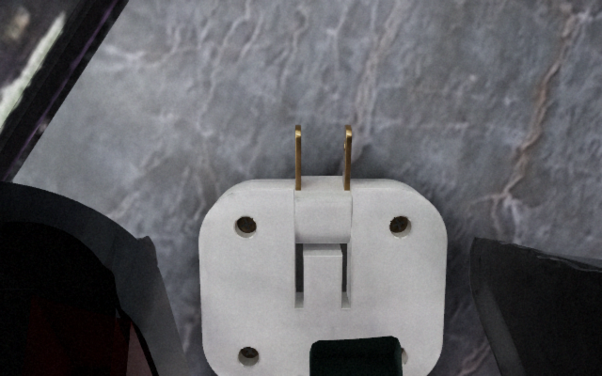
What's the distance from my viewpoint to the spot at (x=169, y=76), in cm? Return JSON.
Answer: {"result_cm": 14}
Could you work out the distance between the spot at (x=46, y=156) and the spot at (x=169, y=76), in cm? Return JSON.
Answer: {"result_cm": 4}
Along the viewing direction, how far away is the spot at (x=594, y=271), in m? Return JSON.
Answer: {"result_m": 0.08}
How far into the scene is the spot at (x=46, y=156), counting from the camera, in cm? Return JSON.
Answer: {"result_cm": 15}
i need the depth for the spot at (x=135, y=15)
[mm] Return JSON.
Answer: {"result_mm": 140}
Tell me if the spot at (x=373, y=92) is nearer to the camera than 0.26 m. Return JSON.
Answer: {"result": true}
